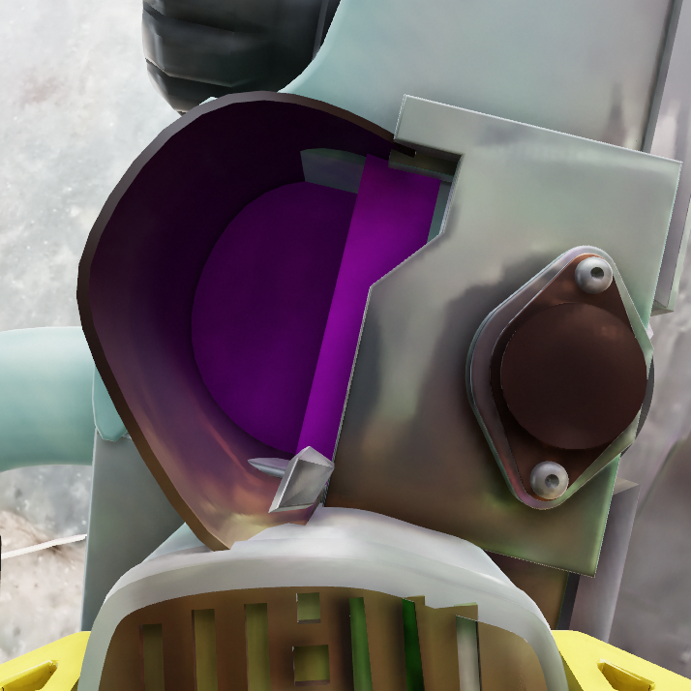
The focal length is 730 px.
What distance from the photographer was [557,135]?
0.393 feet

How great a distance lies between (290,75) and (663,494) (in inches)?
6.37

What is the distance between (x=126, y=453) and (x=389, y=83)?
0.267 ft

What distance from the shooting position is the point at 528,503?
113mm

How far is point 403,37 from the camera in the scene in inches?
5.24

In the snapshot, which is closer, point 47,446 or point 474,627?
point 474,627

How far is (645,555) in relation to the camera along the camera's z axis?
220 millimetres

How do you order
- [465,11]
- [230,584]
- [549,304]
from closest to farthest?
1. [230,584]
2. [549,304]
3. [465,11]

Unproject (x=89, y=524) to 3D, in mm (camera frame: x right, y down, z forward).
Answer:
(-45, 31, 127)

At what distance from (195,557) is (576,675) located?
0.048 metres

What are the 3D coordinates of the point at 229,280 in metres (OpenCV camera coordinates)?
(-0.024, -0.014, 0.153)

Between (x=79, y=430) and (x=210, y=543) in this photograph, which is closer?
(x=210, y=543)

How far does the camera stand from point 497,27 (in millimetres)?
133

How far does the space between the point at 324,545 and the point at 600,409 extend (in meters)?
0.048

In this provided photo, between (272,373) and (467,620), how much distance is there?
0.258 ft

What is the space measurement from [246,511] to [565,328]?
0.179ft

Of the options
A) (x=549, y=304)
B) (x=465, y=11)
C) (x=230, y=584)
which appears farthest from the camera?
(x=465, y=11)

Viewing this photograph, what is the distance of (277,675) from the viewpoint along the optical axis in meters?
0.081

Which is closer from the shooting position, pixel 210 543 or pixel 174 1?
pixel 210 543

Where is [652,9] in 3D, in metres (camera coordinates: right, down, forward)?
(0.057, -0.062, 0.134)

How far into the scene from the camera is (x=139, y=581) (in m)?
0.083

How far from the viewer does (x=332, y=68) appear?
0.133 m

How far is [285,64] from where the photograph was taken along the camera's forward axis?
0.521ft
